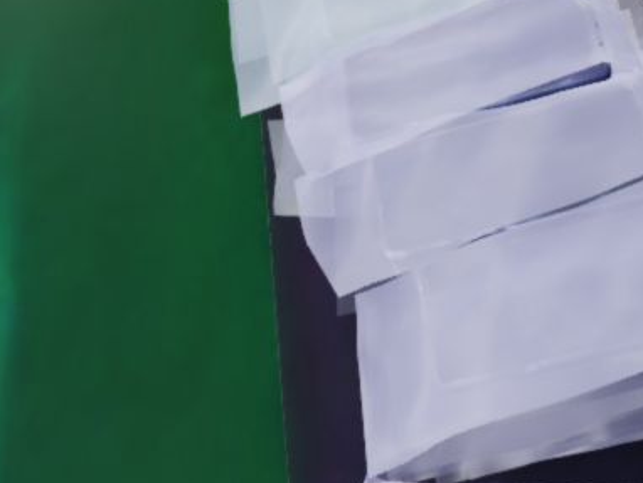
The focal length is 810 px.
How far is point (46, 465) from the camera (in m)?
0.583
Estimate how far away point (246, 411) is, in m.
0.553
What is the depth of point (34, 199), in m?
0.696
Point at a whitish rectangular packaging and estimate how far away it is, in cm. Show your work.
Position in the image: (598, 300)
Endpoints: (519, 225), (580, 393)
Size in the image = sqrt((580 - 519)**2 + (393 - 225)**2) = 179 px
Physical size ~ 8.3 cm
Depth = focal length * physical size / size in the image = 810 * 8.3 / 179 = 37.6 cm
